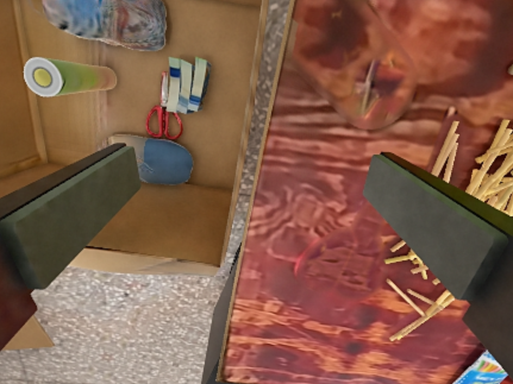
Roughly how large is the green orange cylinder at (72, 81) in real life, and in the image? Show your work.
Actual span ≈ 17.7 cm
Opposite edges: (23, 74), (114, 87)
Span in pixels = sqrt((114 - 23)^2 + (87 - 74)^2) = 92 px
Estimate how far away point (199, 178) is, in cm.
61.6
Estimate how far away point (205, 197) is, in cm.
55.9
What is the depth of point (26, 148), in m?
0.538
